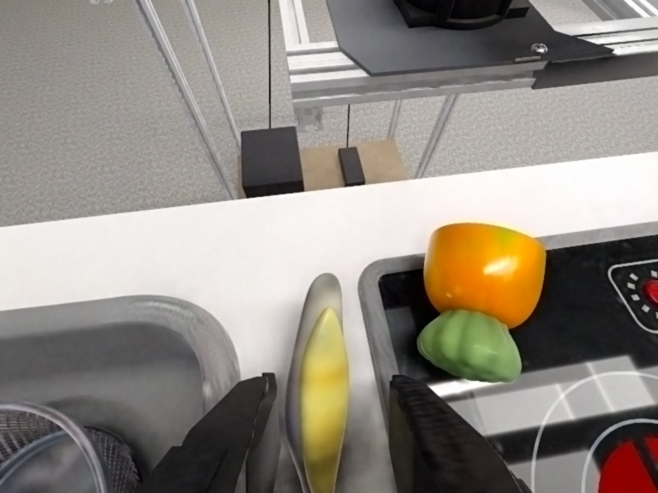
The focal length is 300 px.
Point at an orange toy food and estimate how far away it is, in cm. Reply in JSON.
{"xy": [492, 294], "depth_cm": 8.8}
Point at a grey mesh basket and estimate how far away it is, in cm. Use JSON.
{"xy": [92, 454], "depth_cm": 10.9}
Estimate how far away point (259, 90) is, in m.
1.221
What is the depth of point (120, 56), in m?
1.319
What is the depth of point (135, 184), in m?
0.998
